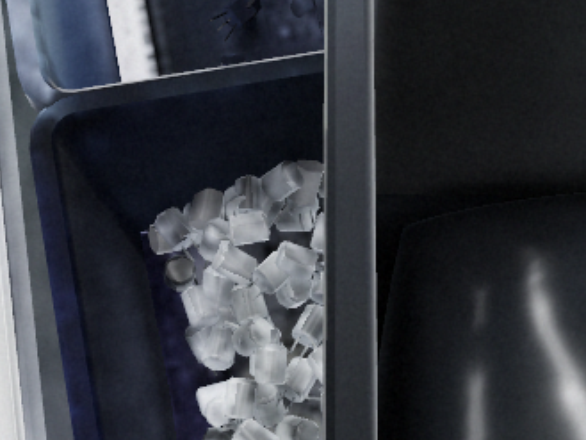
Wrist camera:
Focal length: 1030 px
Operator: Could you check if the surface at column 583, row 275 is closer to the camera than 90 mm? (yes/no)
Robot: No.
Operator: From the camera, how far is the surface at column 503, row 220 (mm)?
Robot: 124 mm or so.
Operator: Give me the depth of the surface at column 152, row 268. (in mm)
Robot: It's 178 mm away.
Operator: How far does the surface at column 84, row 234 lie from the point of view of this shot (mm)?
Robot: About 146 mm.
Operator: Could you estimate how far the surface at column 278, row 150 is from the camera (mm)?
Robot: It's 164 mm away.
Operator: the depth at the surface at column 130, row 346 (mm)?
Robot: 159 mm.
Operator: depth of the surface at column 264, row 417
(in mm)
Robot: About 164 mm.
